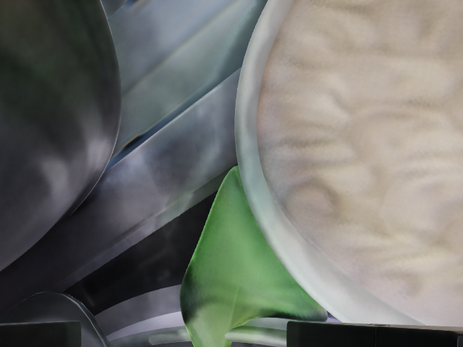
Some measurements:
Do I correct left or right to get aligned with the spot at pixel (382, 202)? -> Right.
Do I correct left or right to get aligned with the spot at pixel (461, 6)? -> Right.
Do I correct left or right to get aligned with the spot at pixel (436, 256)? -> Right.
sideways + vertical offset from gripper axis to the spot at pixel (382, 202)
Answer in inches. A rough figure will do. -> 4in to the right / 2in up.
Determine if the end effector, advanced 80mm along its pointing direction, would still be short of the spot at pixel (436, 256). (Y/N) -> N.
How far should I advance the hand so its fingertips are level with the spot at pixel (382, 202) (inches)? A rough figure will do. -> 2in.
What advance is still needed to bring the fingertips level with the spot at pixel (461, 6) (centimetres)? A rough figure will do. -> 4cm.
